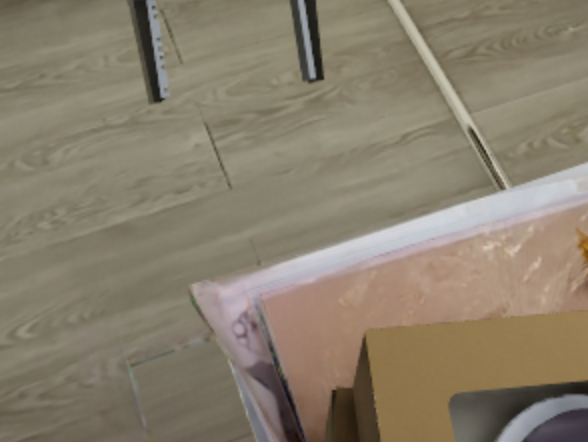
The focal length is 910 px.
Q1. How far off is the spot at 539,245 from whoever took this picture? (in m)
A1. 0.582

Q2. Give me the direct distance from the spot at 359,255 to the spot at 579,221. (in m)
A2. 0.144

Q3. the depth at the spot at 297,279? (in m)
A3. 0.604

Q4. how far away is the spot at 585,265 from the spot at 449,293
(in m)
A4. 0.088

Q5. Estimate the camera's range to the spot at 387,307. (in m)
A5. 0.562

